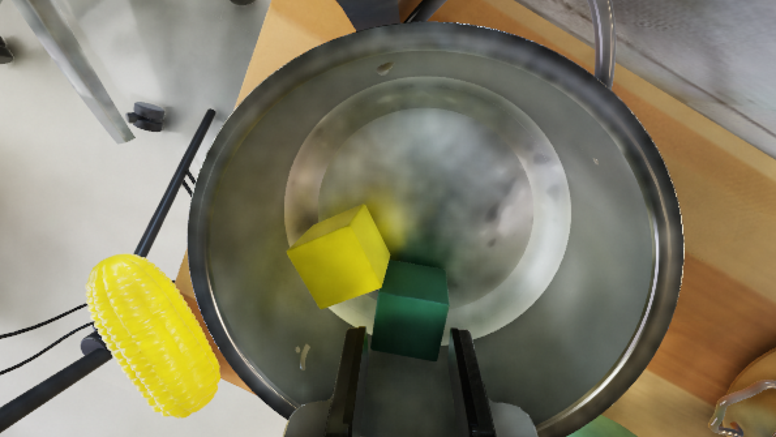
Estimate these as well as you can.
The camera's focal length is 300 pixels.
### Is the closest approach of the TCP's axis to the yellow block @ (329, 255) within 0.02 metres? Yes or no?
No.

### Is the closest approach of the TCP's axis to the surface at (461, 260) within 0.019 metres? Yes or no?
No.

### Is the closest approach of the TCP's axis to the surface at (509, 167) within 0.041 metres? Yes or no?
No.

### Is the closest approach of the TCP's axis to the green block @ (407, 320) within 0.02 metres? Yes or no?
Yes.

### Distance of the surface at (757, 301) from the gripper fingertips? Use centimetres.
~16.7 centimetres.

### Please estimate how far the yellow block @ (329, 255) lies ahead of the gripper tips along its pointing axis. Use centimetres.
~1.3 centimetres.

